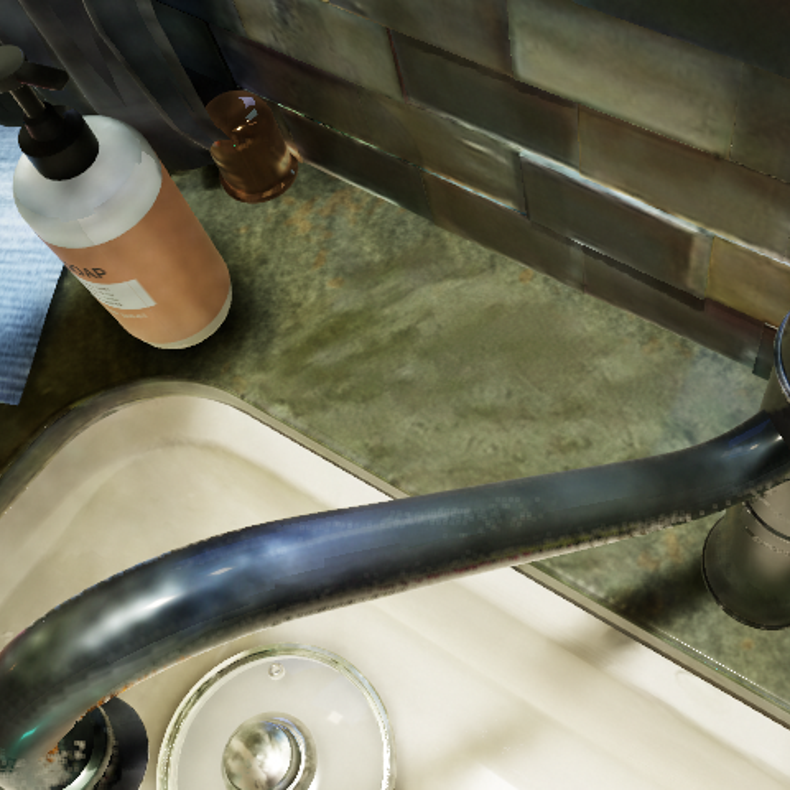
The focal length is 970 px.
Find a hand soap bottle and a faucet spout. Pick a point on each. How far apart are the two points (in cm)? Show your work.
Hand soap bottle: at (124, 247), depth ≈ 45.0 cm
Faucet spout: at (22, 731), depth ≈ 19.3 cm
Difference in the image plane ≈ 15.8 cm
Depth difference = 45.0 - 19.3 = 25.7 cm
Distance = √(difference in the image plane² + depth difference²) = √(15.8² + 25.7²) = 30.2 cm
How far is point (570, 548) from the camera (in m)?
0.255
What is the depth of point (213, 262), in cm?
51.3
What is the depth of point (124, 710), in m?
0.248
